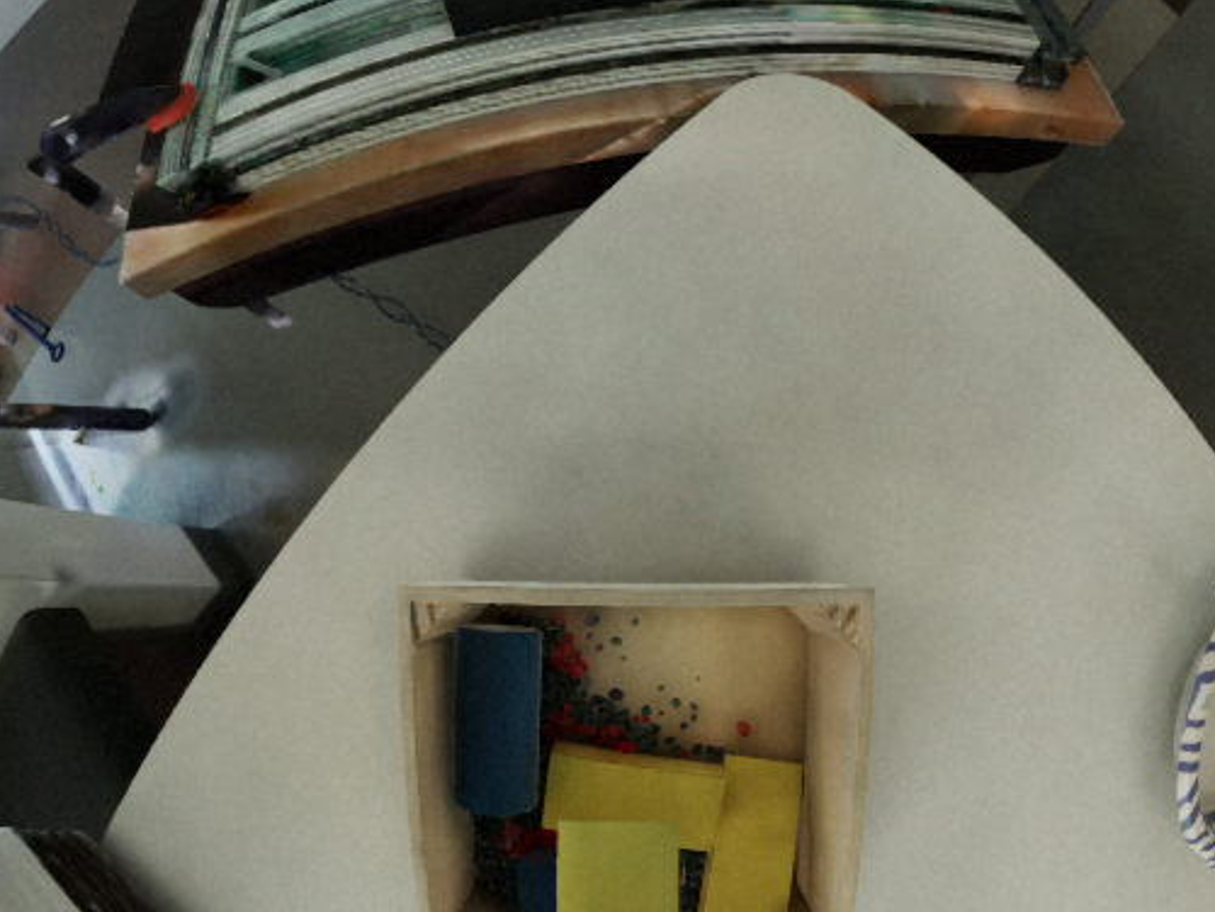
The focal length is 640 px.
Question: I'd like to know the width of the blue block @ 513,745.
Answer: In reality, the blue block @ 513,745 is 2.7 cm wide.

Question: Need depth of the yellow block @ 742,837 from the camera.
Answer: The camera sees the yellow block @ 742,837 at a depth of 20.2 cm.

